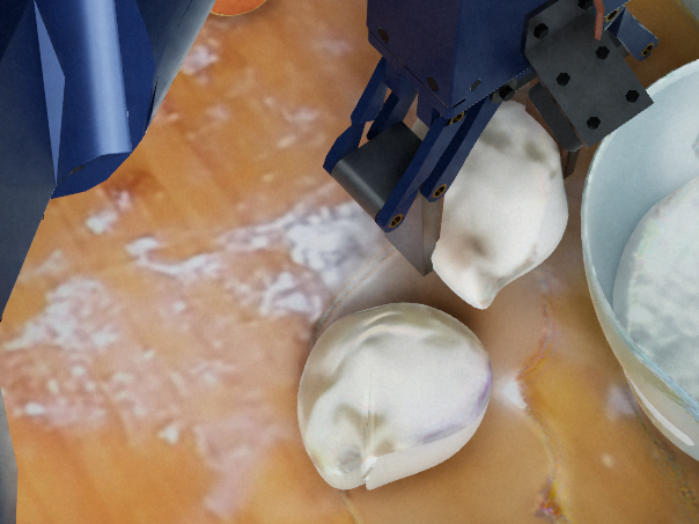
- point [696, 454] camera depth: 76.4 cm
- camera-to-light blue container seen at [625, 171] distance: 77.3 cm
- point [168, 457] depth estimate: 77.3 cm
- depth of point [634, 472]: 77.5 cm
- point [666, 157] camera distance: 78.7 cm
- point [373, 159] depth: 72.4 cm
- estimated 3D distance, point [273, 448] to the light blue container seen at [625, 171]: 15.4 cm
